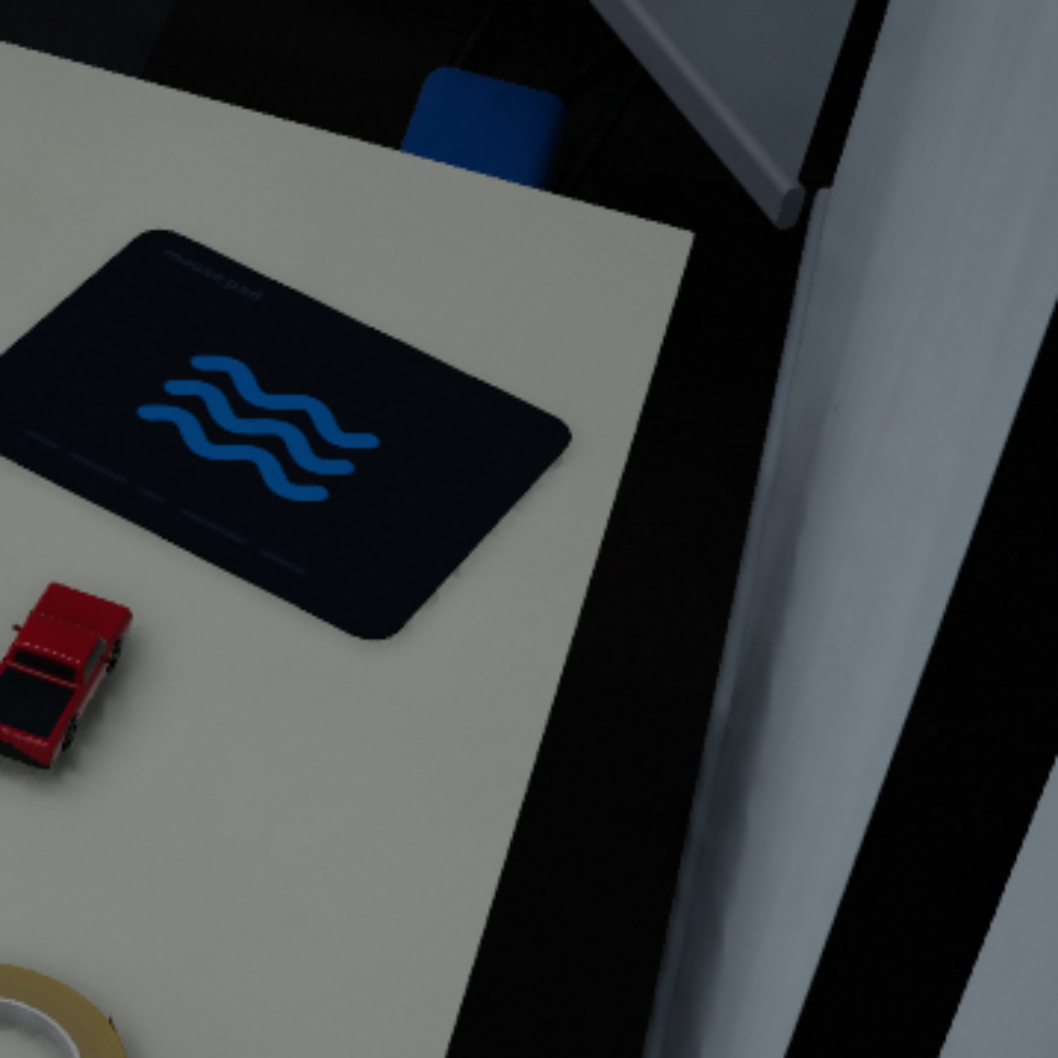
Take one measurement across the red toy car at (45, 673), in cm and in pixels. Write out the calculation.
Physical size: about 4.3 cm
Endpoints: (6, 654), (90, 696)
Size in the image = sqrt((90 - 6)^2 + (696 - 654)^2) = 94 px
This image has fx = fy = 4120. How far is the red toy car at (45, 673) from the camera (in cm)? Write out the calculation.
Depth = focal length * physical size / size in the image = 4120 * 4.3 / 94 = 188.5 cm
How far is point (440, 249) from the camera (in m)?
2.184
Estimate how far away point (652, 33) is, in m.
2.951
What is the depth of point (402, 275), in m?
2.161
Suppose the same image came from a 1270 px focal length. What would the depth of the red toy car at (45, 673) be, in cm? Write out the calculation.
Depth = focal length * physical size / size in the image = 1270 * 4.3 / 94 = 58.1 cm
